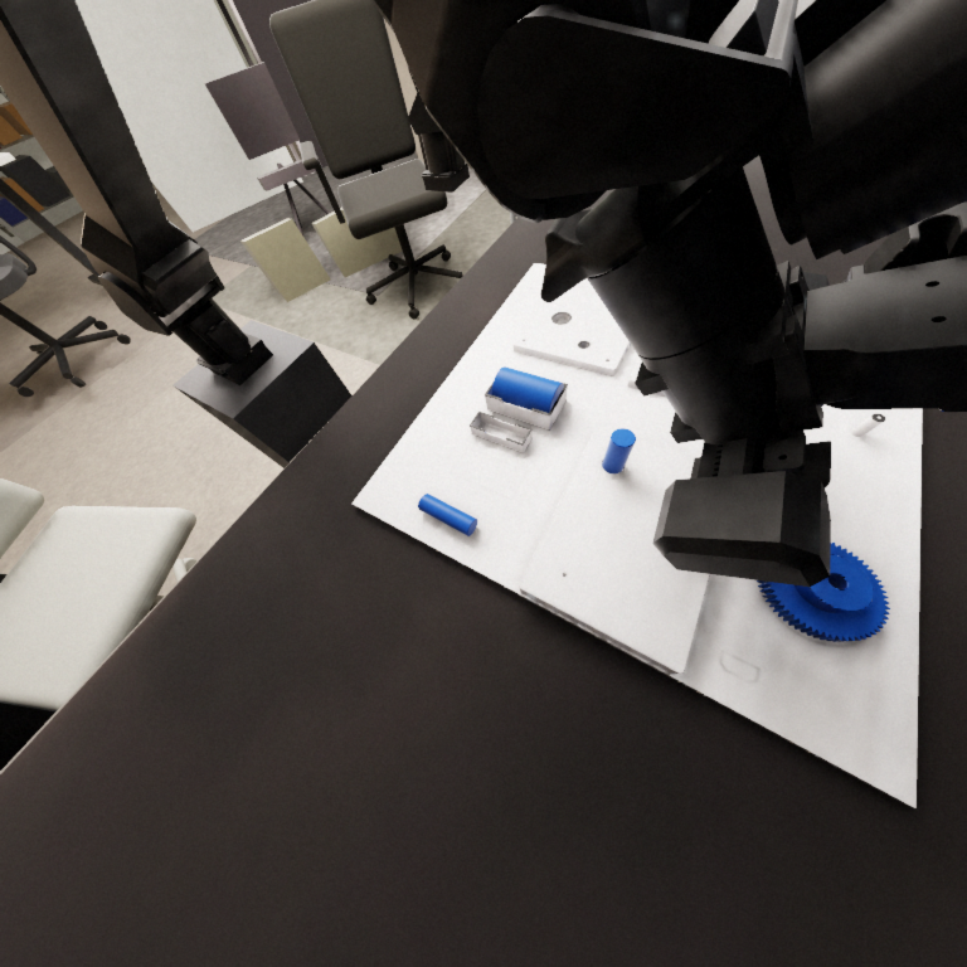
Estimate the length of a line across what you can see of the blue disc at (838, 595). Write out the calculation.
Real span ≈ 5.8 cm
Edges: (788, 622), (876, 577)
Span in pixels = √((876 − 788)² + (622 − 577)²) = 99 px
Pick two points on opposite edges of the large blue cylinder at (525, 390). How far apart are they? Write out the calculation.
Real span ≈ 5.9 cm
Edges: (493, 381), (556, 399)
Span in pixels = √((556 − 493)² + (399 − 381)²) = 66 px
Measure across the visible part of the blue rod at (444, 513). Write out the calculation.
Real span ≈ 5.1 cm
Edges: (419, 500), (474, 528)
Span in pixels = √((474 − 419)² + (528 − 500)²) = 62 px
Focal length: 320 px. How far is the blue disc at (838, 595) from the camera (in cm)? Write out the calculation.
Distance = focal length × real span / span in pixels = 320 × 5.8 / 99 = 18.7 cm
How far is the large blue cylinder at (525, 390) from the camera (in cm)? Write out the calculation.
Distance = focal length × real span / span in pixels = 320 × 5.9 / 66 = 28.6 cm
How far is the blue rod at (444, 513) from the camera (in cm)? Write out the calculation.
Distance = focal length × real span / span in pixels = 320 × 5.1 / 62 = 26.3 cm
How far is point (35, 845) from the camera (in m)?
0.211
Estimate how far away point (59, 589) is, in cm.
78.3
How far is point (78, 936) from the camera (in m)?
0.187
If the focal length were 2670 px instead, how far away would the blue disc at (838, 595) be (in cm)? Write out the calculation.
Distance = focal length × real span / span in pixels = 2670 × 5.8 / 99 = 156.4 cm
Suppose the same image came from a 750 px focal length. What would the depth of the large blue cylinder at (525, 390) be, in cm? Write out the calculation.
Distance = focal length × real span / span in pixels = 750 × 5.9 / 66 = 67.0 cm
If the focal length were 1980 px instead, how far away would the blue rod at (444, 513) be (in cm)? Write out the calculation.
Distance = focal length × real span / span in pixels = 1980 × 5.1 / 62 = 162.9 cm
